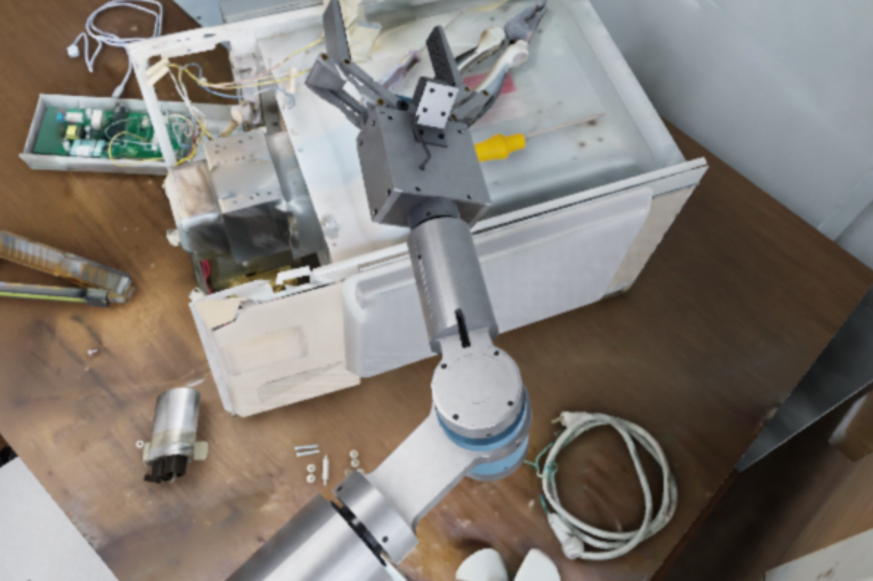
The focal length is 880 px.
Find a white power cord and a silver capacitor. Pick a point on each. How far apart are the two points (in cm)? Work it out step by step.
White power cord: at (578, 422), depth ≈ 97.7 cm
Silver capacitor: at (168, 456), depth ≈ 90.8 cm
Difference in the image plane ≈ 43.5 cm
Depth difference = 97.7 - 90.8 = 6.9 cm
Total distance = √(difference in the image plane² + depth difference²) = √(43.5² + 6.9²) = 44.0 cm
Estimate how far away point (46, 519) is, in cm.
131.5
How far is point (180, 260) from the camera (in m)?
1.07
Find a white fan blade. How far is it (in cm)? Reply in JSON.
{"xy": [480, 568], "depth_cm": 89.3}
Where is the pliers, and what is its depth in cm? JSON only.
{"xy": [491, 43], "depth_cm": 89.2}
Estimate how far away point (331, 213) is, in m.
0.82
